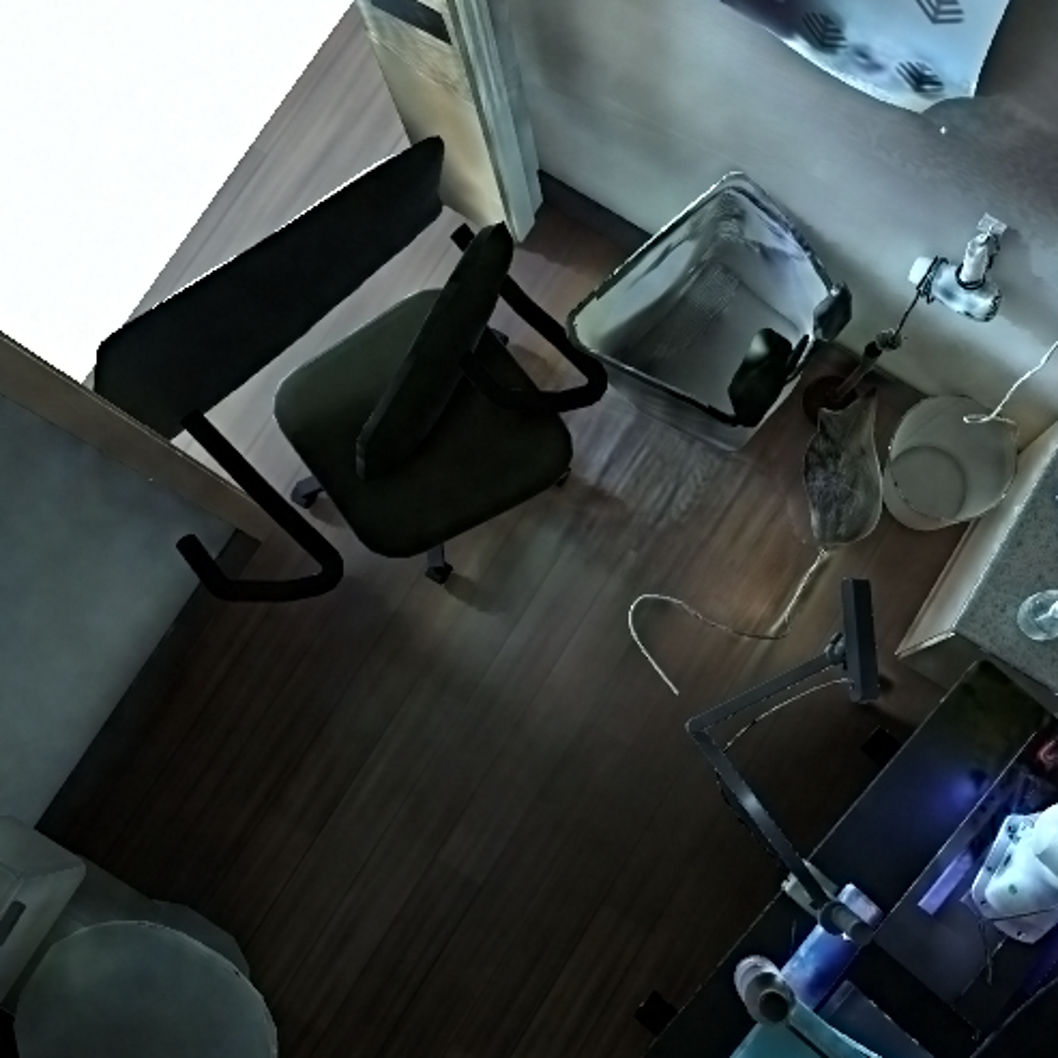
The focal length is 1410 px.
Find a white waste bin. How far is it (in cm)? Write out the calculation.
Location: (964, 468)
Endpoints: (949, 392), (949, 525)
Span in the image = 525 − 392 = 133 px
True span ≈ 29.3 cm
Distance from the camera = focal length × true span ÷ span in the image = 1410 × 29.3 ÷ 133 = 310.6 cm
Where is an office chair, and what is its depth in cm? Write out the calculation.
Location: (380, 408)
Endpoints: (334, 507), (553, 319)
Span in the image = √((553 − 334)² + (507 − 319)²) = 289 px
True span ≈ 57.1 cm
Distance from the camera = focal length × true span ÷ span in the image = 1410 × 57.1 ÷ 289 = 278.6 cm
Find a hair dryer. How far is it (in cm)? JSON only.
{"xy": [971, 295], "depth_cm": 244.7}
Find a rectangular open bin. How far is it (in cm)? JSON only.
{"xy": [653, 320], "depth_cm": 301.2}
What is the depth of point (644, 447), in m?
3.333
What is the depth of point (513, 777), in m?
3.199
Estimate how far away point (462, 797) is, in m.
3.188
